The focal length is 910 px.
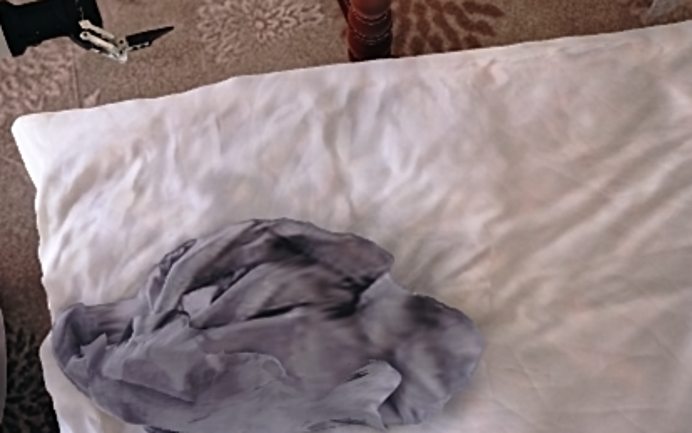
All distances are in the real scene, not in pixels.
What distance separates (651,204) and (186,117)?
0.885 metres

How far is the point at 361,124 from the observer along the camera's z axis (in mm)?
1711

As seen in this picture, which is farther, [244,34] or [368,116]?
[244,34]

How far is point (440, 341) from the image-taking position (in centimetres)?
160.4

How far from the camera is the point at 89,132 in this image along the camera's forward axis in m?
1.675

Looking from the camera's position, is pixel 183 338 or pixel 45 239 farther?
pixel 45 239

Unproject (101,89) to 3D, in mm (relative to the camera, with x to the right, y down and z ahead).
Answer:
(-604, -317, 2302)

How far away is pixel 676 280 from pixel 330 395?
0.682m

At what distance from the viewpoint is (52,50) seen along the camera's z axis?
2.310 meters

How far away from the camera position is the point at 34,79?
90.55 inches

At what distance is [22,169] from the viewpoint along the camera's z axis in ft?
7.460

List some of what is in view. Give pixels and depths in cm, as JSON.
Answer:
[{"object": "grey clothes", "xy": [343, 325], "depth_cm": 157.9}, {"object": "reddish-brown wooden clothes stand", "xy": [365, 14], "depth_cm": 176.0}]

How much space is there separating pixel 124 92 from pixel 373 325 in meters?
1.057

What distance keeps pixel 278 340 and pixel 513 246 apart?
18.24 inches

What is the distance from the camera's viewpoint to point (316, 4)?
2344 millimetres

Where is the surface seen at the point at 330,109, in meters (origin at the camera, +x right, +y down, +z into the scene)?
(-0.029, -0.200, 1.703)

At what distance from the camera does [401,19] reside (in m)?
2.347

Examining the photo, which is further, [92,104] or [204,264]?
[92,104]
